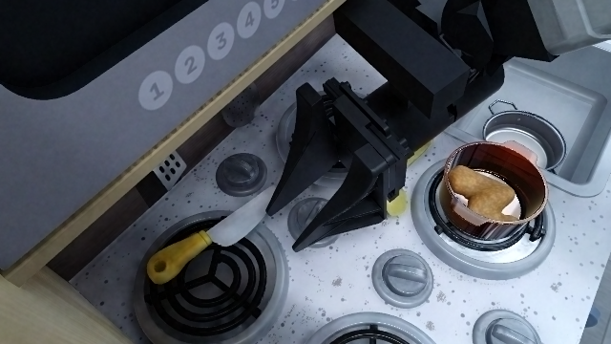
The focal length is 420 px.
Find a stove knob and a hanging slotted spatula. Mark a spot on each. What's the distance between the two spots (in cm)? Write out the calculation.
Stove knob: pixel (408, 269), depth ≈ 35.5 cm
Hanging slotted spatula: pixel (181, 167), depth ≈ 39.8 cm
Difference in the image plane ≈ 22.2 cm
Depth difference = 39.8 - 35.5 = 4.3 cm
Total distance = √(difference in the image plane² + depth difference²) = √(22.2² + 4.3²) = 22.6 cm
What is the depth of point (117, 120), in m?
0.14
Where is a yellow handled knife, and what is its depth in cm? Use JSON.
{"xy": [158, 268], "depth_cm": 35.3}
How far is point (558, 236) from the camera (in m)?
0.39
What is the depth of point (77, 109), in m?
0.12
